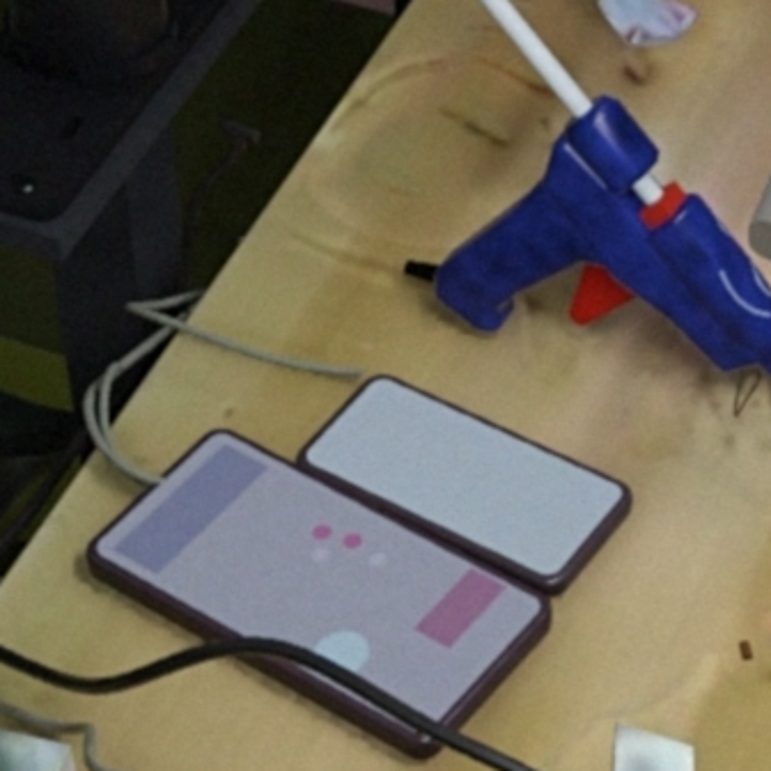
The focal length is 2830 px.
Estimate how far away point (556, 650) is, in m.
0.968
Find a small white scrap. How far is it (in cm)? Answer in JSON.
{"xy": [632, 21], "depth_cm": 117.7}
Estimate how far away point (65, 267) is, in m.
1.228
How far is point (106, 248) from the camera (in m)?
1.208
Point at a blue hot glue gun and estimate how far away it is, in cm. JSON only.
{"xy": [590, 193], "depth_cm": 100.0}
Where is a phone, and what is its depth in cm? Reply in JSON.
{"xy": [478, 471], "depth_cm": 100.9}
